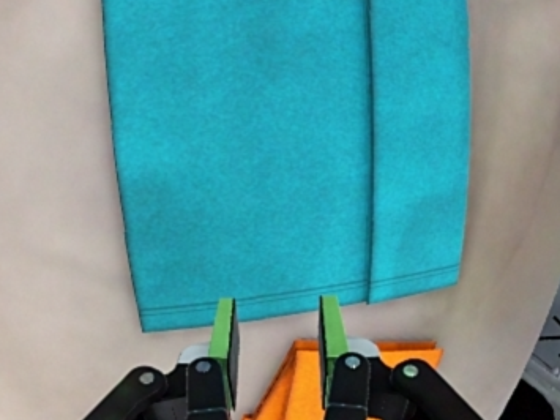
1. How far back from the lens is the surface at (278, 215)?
23.8 cm
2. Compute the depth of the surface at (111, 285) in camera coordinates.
22.8 cm
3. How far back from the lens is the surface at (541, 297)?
33.8 cm
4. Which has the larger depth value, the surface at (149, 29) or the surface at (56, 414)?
the surface at (56, 414)
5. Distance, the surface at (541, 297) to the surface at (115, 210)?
41.5 cm
